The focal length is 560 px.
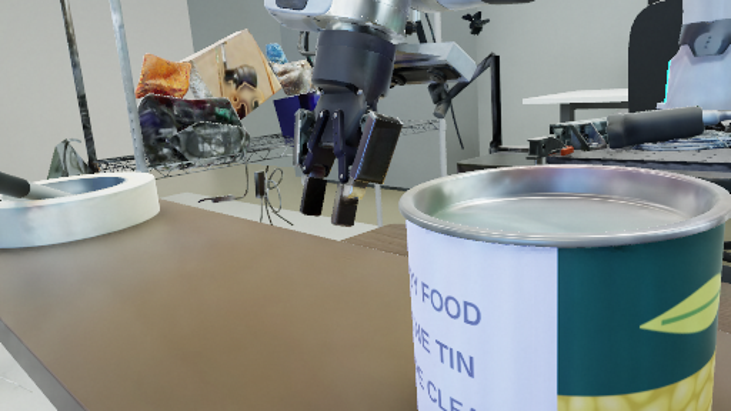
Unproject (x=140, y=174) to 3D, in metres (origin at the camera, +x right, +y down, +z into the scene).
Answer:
(-0.163, -0.022, 0.407)

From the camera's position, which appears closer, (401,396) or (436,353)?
(436,353)

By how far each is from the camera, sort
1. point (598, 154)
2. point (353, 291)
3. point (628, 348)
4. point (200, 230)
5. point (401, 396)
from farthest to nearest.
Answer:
point (598, 154) > point (200, 230) > point (353, 291) > point (401, 396) > point (628, 348)

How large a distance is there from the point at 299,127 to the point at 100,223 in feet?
0.859

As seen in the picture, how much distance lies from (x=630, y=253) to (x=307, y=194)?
47.2 centimetres

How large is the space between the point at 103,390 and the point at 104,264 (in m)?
0.134

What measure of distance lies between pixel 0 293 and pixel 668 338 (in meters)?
0.270

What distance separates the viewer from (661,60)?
2062 millimetres

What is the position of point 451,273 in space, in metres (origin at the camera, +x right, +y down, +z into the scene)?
(0.016, 0.013, 0.105)

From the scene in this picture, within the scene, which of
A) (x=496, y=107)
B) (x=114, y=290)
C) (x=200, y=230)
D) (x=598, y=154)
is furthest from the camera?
(x=496, y=107)

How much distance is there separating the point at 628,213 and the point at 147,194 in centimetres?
31.9

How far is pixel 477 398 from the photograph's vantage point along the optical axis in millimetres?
107

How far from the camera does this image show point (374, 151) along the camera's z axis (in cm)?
47.8

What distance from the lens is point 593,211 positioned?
0.132 meters

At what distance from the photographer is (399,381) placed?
0.515 ft

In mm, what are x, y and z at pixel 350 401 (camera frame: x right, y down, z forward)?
(-4, 52, 149)

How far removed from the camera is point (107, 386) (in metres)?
0.167

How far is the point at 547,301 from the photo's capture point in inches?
3.73

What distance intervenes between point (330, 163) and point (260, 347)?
15.13 inches

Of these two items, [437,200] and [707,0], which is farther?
[707,0]

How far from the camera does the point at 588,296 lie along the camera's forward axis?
93mm

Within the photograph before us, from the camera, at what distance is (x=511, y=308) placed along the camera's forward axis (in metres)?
0.098

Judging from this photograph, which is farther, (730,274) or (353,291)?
(730,274)
